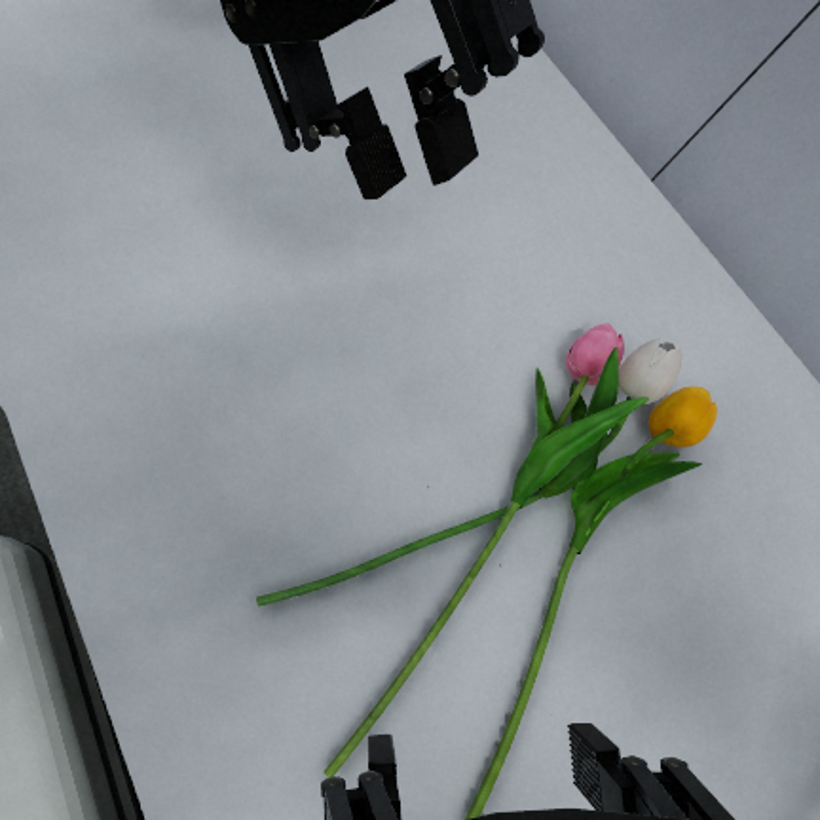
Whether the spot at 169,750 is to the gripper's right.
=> nope
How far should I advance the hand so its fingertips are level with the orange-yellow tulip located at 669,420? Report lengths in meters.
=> around 0.170 meters
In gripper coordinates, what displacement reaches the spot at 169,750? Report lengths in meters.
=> left: 0.124 meters, then down: 0.030 meters, then forward: 0.078 meters
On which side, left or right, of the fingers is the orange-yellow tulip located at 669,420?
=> right
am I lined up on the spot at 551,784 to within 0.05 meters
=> nope
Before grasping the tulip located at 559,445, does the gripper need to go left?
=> nope
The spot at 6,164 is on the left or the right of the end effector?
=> left
